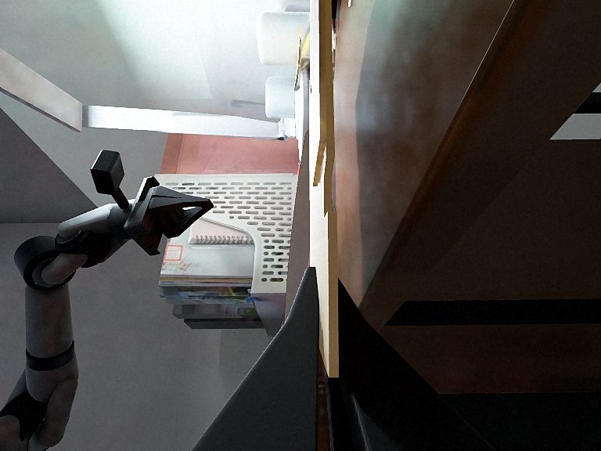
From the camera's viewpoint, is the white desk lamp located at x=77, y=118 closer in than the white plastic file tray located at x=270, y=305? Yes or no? yes
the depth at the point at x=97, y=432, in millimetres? 969 millimetres
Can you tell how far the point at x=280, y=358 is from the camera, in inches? 2.8 inches
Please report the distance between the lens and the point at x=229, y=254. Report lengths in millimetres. 650 millimetres
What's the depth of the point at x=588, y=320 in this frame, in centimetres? 51.9 centimetres
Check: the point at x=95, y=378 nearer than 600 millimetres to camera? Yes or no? no
